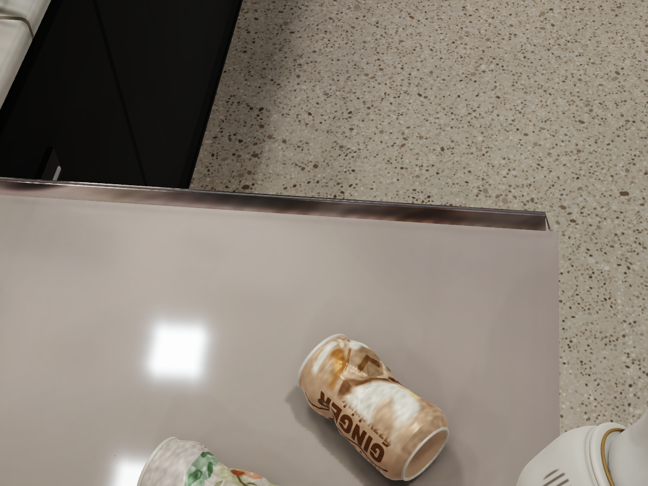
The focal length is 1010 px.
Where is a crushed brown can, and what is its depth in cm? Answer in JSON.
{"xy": [352, 386], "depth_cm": 75.7}
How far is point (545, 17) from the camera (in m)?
2.316
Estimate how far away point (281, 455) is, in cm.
78.5
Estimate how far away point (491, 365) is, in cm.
82.6
